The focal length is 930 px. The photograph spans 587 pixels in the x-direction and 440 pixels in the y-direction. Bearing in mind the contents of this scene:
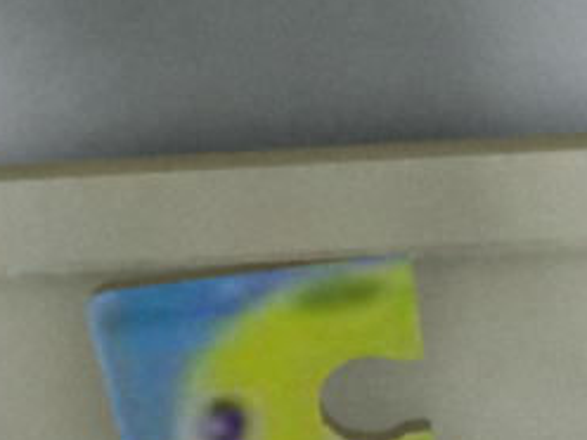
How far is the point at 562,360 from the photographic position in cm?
8.7

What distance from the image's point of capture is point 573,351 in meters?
0.086

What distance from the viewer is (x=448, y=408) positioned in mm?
89

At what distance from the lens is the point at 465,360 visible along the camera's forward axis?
8.7 cm

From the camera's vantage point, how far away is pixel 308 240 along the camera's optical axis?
0.080 metres

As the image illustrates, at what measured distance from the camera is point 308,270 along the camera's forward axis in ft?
0.267

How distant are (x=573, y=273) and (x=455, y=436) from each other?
20mm

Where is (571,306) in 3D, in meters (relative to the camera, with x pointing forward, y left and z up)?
(0.084, -0.025, -0.008)

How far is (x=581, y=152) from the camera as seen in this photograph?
0.076 metres

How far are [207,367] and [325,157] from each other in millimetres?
23

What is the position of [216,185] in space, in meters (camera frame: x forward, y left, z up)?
(0.079, 0.006, 0.003)

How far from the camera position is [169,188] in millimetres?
79

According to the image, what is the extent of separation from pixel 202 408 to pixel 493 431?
2.8 cm

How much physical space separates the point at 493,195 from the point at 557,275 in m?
0.011

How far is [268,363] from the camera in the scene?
0.085 metres

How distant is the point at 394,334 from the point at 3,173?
3.7 cm

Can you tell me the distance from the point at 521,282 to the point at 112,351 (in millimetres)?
38

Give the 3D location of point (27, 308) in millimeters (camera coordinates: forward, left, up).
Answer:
(87, 25, -8)
